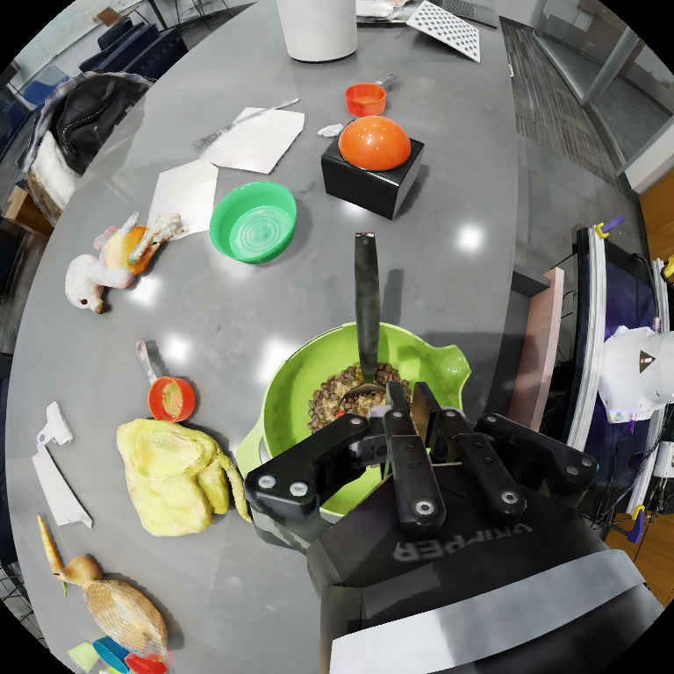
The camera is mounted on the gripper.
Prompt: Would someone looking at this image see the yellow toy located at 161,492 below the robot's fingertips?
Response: Yes.

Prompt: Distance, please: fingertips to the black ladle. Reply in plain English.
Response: The separation between the fingertips and the black ladle measures 106 millimetres.

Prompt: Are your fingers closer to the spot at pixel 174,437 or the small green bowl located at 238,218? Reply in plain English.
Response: The fingertips lie closer to one of the spot at pixel 174,437 and the small green bowl located at 238,218: the spot at pixel 174,437.

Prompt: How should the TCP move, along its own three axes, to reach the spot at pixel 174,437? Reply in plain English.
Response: In the end effector's own frame, reaching the spot at pixel 174,437 takes a move of 240 millimetres left, 118 millimetres down and 97 millimetres forward.

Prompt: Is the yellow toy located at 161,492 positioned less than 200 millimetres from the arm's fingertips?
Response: No.

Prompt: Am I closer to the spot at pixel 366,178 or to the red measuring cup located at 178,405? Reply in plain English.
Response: Of the red measuring cup located at 178,405 and the spot at pixel 366,178, the fingertips are closer to the spot at pixel 366,178.

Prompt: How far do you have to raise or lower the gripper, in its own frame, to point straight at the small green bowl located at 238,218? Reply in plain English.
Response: The up/down move of the end effector in its own frame that lines it up with the small green bowl located at 238,218 is 142 millimetres up.

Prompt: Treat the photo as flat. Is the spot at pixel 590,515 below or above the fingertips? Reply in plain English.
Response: The spot at pixel 590,515 appears below the fingertips in the photo.

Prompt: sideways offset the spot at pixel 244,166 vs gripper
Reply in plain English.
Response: The lateral shift required before the jaws line up with the spot at pixel 244,166 is 206 millimetres left.

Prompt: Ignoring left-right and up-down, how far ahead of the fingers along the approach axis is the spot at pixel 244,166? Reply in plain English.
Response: The along-axis distance from the fingertips to the spot at pixel 244,166 works out to 307 millimetres.

